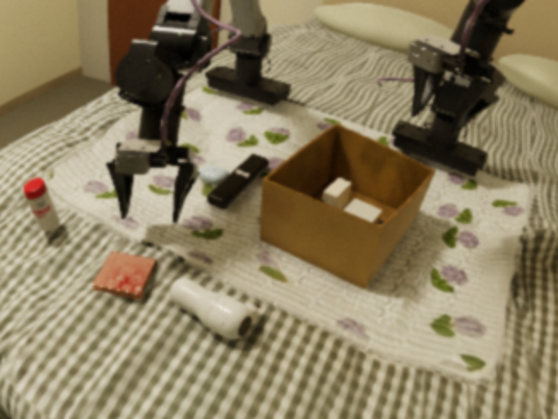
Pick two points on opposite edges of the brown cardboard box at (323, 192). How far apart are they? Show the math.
Actual size ≈ 22.0 cm
Edges: (274, 169), (405, 232)
Size in the image = √((405 − 274)² + (232 − 169)²) = 145 px
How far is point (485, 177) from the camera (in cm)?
92.0
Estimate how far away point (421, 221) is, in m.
0.789
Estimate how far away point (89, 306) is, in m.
0.498
